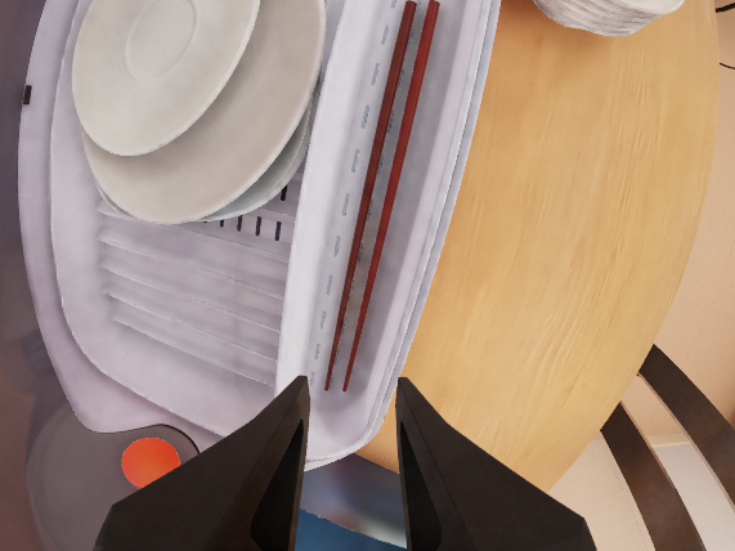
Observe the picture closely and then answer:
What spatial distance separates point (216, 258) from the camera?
19.9cm

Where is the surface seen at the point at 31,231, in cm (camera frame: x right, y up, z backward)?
(-24.7, 3.3, -14.1)

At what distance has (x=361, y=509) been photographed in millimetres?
221

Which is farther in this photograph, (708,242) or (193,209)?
(708,242)

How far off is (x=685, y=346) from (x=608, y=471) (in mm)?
675

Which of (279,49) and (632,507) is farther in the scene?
(632,507)

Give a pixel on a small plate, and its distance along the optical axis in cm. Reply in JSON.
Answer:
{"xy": [149, 31], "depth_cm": 11.8}

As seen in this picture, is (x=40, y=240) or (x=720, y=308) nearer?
(x=40, y=240)

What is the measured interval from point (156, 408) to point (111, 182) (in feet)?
0.554

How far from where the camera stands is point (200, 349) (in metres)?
0.228

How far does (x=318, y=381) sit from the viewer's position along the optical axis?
0.221 metres

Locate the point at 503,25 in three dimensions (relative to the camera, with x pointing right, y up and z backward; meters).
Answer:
(0.091, 0.166, -0.154)

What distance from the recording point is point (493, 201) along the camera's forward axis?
19.7cm

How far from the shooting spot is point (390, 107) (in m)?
0.149

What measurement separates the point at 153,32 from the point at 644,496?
23.25 inches

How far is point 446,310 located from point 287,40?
19.8 cm

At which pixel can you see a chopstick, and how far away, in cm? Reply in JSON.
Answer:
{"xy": [385, 215], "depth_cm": 16.9}

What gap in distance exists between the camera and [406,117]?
0.149m

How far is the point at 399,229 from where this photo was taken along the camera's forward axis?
177mm
